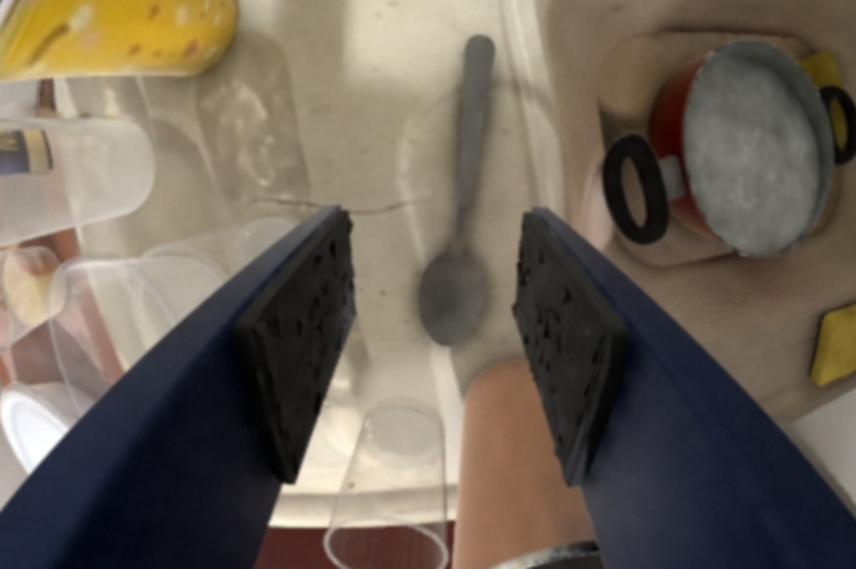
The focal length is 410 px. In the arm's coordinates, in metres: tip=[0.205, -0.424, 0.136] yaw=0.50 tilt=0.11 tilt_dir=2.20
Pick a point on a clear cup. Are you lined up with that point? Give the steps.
Clear cup: pixel (395, 447)
Going straight down, the gripper lands at: (443, 195)
Offset right in the image: about -0.025 m
Offset up in the image: about -0.137 m
Image right, in the arm's axes = (cos(yaw), sin(yaw)) = (cos(0.50), sin(0.50)) = (0.878, 0.479)
Image up, in the arm's axes = (-sin(yaw), cos(yaw)) = (-0.479, 0.878)
Move = offset right * image right + offset up * image up = -0.025 * (0.878, 0.479) + (-0.137) * (-0.479, 0.878) = (0.044, -0.132) m
Target = tip + move = (0.205, -0.424) + (0.044, -0.132) = (0.249, -0.556) m
Length of the move = sqrt(0.044^2 + (-0.132)^2) = 0.139 m
Lined up (within 0.02 m)? 0.139 >= 0.02, so no
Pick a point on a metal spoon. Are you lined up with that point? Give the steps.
Metal spoon: pixel (458, 312)
Going straight down, the gripper lands at: (443, 195)
Offset right in the image: about 0.012 m
Offset up in the image: about -0.072 m
Image right, in the arm's axes = (cos(yaw), sin(yaw)) = (cos(0.50), sin(0.50)) = (0.878, 0.479)
Image up, in the arm's axes = (-sin(yaw), cos(yaw)) = (-0.479, 0.878)
Move = offset right * image right + offset up * image up = 0.012 * (0.878, 0.479) + (-0.072) * (-0.479, 0.878) = (0.045, -0.057) m
Target = tip + move = (0.205, -0.424) + (0.045, -0.057) = (0.250, -0.481) m
Length of the move = sqrt(0.045^2 + (-0.057)^2) = 0.073 m
Lined up (within 0.02 m)? 0.073 >= 0.02, so no
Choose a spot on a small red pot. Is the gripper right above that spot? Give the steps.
Small red pot: pixel (705, 141)
Going straight down, the gripper lands at: (443, 195)
Offset right in the image: about 0.210 m
Offset up in the image: about 0.052 m
Image right, in the arm's axes = (cos(yaw), sin(yaw)) = (cos(0.50), sin(0.50)) = (0.878, 0.479)
Image up, in the arm's axes = (-sin(yaw), cos(yaw)) = (-0.479, 0.878)
Move = offset right * image right + offset up * image up = 0.210 * (0.878, 0.479) + 0.052 * (-0.479, 0.878) = (0.159, 0.146) m
Target = tip + move = (0.205, -0.424) + (0.159, 0.146) = (0.364, -0.278) m
Length of the move = sqrt(0.159^2 + 0.146^2) = 0.216 m
Lined up (within 0.02 m)? 0.216 >= 0.02, so no
